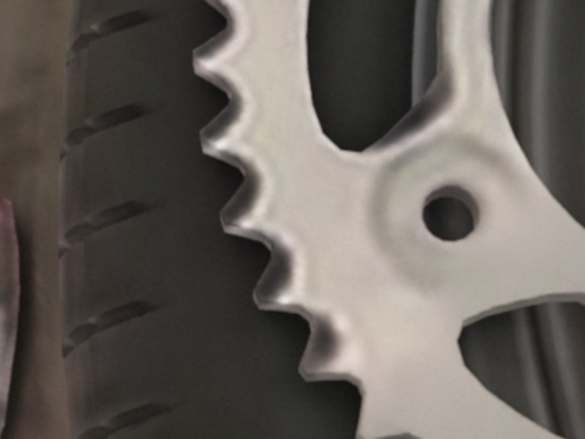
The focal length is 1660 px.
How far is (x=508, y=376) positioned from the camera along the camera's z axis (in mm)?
247

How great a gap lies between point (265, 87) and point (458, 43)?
0.097ft

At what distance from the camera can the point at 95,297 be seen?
25.6cm

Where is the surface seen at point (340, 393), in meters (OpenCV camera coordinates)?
(0.007, 0.025, 0.240)

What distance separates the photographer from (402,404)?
232mm

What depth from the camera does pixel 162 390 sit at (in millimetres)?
244

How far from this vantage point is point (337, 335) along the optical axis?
0.234 m

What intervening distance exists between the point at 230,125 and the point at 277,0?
2.1 centimetres

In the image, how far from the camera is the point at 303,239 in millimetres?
238

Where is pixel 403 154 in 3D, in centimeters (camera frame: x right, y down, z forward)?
(1.6, -0.9, 24.1)

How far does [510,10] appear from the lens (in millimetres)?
264

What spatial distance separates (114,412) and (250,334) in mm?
25

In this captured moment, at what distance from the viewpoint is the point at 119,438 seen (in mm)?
248

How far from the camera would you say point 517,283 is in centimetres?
23.6

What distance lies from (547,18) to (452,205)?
44mm

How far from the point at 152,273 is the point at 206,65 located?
3.2 cm

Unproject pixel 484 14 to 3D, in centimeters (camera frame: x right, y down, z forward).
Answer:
(2.9, -3.1, 24.7)
